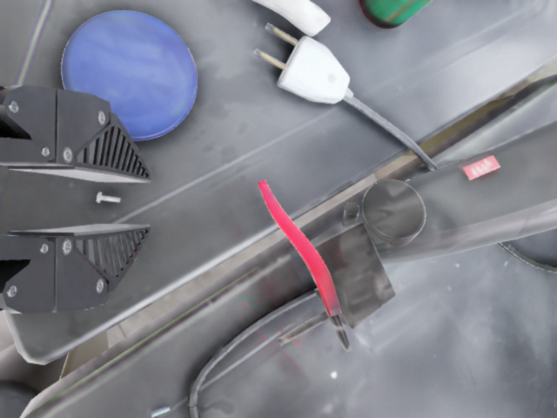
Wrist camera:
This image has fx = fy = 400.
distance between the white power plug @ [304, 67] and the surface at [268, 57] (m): 0.022
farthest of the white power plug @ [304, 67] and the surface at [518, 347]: surface at [518, 347]
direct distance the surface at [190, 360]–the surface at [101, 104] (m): 0.159
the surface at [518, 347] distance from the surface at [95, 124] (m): 0.340
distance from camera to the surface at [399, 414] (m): 0.285
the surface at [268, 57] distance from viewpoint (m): 0.241
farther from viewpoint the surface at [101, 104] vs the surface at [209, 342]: surface at [209, 342]
